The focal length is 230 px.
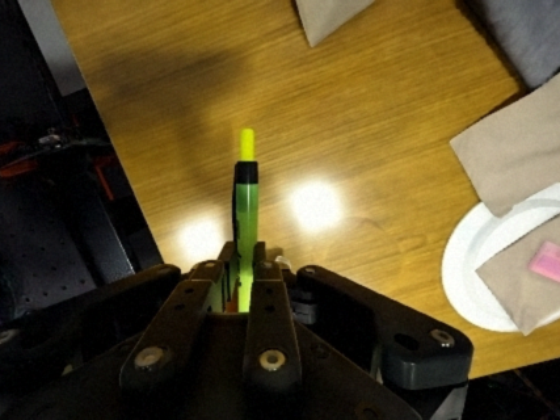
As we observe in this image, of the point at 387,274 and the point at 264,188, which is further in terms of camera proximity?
the point at 387,274

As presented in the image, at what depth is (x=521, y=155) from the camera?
0.27 m

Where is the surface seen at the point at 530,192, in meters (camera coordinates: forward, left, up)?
(0.279, -0.272, 0.020)

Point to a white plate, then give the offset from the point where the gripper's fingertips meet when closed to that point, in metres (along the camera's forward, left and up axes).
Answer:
(472,234), offset (0.136, -0.241, 0.002)

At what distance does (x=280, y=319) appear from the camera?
2.39 inches

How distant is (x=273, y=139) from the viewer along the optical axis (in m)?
0.25

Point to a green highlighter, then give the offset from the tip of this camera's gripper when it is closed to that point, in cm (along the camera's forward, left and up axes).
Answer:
(245,222), offset (-1.5, -0.2, 2.2)

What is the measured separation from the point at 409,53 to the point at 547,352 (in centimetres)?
41.3

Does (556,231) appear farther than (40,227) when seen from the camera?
Yes

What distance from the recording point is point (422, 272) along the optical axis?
297mm

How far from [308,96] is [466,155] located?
18.4cm

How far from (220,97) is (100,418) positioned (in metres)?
0.26

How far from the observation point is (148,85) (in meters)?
0.23

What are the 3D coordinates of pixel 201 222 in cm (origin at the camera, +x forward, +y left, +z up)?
(26.7, 9.5, -1.5)

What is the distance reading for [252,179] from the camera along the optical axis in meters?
0.13

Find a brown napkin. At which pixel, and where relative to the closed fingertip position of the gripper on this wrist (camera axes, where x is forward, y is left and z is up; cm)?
(523, 302), offset (14.6, -30.4, -7.8)

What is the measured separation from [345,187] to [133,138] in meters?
0.24

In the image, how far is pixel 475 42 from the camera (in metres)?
0.25

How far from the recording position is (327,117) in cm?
25.4

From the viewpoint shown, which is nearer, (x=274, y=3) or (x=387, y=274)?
(x=274, y=3)
